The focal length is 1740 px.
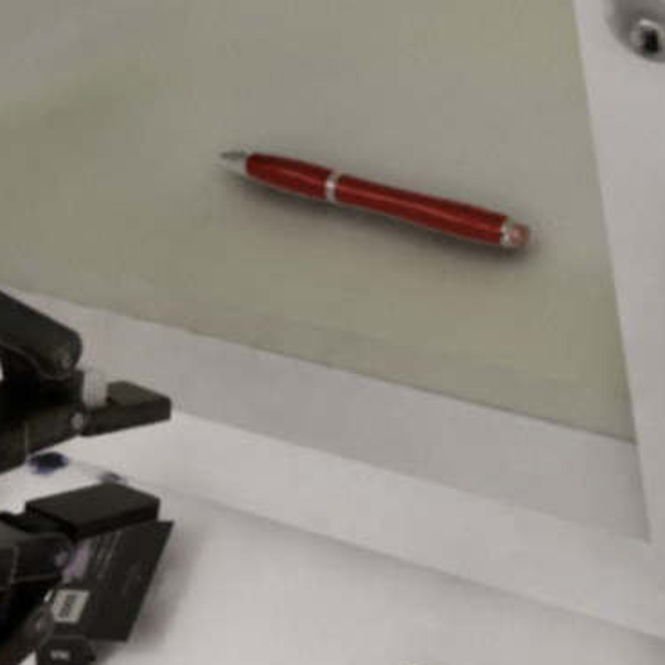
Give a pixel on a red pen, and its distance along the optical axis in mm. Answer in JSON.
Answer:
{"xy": [423, 214], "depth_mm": 618}

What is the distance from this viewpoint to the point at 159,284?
63.7 cm

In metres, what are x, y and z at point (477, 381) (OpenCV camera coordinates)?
(0.048, 0.016, 0.578)

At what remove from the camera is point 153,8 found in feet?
2.582

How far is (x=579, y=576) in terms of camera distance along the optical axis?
3.753ft

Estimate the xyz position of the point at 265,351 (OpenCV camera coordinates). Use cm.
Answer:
(-2.4, 0.7, 63.0)

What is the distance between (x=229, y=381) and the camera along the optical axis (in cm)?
65.5

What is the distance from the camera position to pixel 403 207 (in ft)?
2.044

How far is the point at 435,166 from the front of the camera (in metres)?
0.655

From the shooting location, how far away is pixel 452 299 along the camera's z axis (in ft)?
1.957

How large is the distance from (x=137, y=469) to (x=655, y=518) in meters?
0.845

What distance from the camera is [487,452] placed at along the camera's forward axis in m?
0.601

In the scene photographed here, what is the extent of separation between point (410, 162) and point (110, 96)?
15.1cm

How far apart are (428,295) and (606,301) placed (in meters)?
0.062

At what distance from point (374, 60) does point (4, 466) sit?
0.313m
